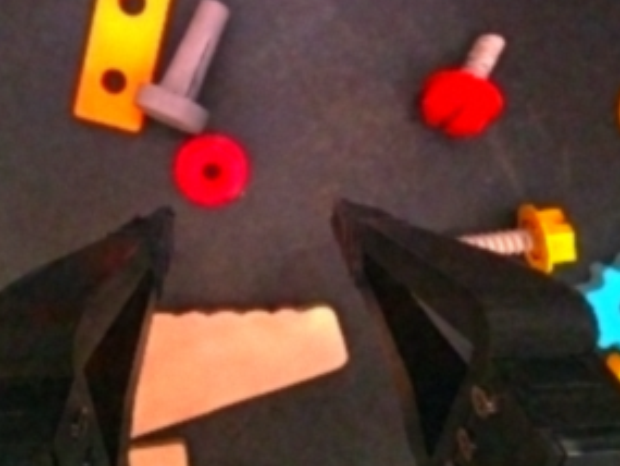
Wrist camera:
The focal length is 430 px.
The grey fastener near (x=194, y=62) lies at roughly seven inches from the camera.
In camera coordinates, the surface at (x=7, y=31) has a depth of six inches.
From where the picture was taken, the light blue gear near (x=612, y=277) is about ten inches away.
The light blue gear near (x=612, y=277) lies at a distance from the grey fastener near (x=194, y=62) of about nine inches.
